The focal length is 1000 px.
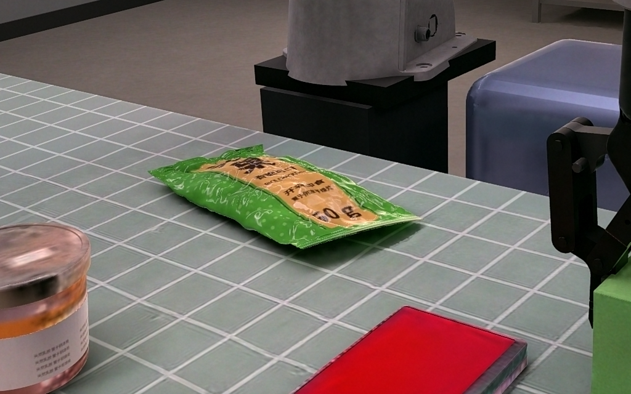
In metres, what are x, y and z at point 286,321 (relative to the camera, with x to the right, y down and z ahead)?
(-0.017, 0.072, 0.580)

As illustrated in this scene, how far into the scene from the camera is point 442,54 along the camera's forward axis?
1031 mm

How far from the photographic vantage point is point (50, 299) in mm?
504

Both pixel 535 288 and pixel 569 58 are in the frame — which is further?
pixel 569 58

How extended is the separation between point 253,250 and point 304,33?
1.226 feet

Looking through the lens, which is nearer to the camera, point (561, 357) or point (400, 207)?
point (561, 357)

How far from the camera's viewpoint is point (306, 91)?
101.1 cm

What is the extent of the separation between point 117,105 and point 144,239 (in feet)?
1.11

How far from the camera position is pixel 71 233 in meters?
0.55

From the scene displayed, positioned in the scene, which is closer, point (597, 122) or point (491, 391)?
point (491, 391)

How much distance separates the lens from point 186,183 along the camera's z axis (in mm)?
750

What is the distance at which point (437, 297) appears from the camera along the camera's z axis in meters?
0.60

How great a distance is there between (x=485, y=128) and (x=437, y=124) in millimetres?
137

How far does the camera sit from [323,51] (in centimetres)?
97.6

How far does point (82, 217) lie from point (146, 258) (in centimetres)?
9.7

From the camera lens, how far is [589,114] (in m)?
0.85

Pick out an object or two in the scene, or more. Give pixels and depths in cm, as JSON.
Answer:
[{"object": "red rectangular slab", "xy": [500, 391], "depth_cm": 49.7}]

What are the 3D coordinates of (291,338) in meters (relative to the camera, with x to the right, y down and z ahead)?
(-0.013, 0.079, 0.562)
